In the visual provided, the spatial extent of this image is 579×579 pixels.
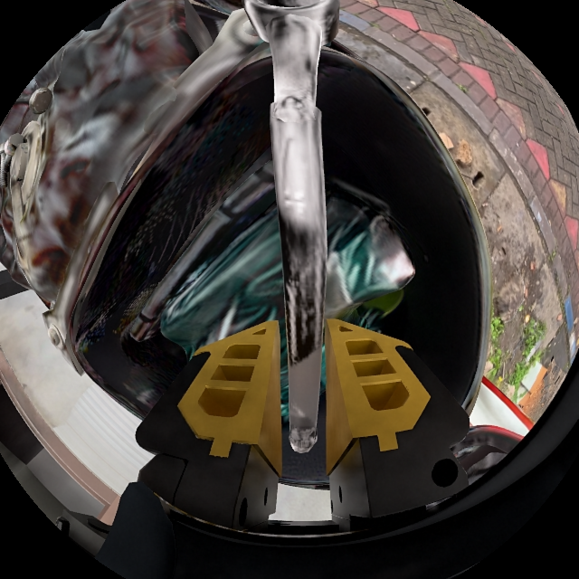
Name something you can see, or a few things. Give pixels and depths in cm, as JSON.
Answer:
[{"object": "silver metal rod", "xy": [298, 199], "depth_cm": 6.4}]

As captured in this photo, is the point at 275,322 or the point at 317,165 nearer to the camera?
the point at 317,165

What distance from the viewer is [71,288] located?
0.08m

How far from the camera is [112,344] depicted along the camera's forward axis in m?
0.13

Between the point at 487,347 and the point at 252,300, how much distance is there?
131mm

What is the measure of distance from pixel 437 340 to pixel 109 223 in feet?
0.67

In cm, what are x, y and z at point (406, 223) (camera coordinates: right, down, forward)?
(7.0, -3.9, 12.2)

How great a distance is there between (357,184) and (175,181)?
0.341ft

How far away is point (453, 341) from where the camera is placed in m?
0.12

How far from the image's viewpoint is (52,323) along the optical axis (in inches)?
3.42

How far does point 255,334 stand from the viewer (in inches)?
3.26

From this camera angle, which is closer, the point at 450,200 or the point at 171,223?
the point at 450,200

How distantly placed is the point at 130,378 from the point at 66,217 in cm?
12.2

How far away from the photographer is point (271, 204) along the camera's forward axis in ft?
0.37

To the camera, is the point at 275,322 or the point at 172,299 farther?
the point at 172,299

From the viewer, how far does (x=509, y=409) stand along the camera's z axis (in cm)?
25.2

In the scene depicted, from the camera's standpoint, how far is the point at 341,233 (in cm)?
12.2

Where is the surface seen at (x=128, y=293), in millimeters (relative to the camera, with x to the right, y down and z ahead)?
(-98, 2, 116)
